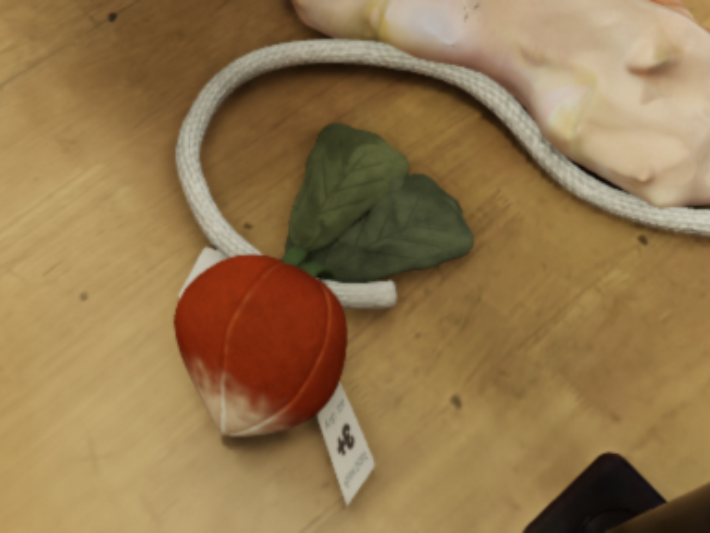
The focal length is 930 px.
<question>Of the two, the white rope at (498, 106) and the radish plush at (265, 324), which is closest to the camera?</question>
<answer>radish plush</answer>
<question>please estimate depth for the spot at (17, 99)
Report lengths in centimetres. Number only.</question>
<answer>52.6</answer>
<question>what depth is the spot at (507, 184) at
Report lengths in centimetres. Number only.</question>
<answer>51.5</answer>
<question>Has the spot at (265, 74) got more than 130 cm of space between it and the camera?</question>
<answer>No</answer>
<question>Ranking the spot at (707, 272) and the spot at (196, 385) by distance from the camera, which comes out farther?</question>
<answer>spot at (707, 272)</answer>
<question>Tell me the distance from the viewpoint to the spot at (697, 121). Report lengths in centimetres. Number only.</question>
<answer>48.3</answer>
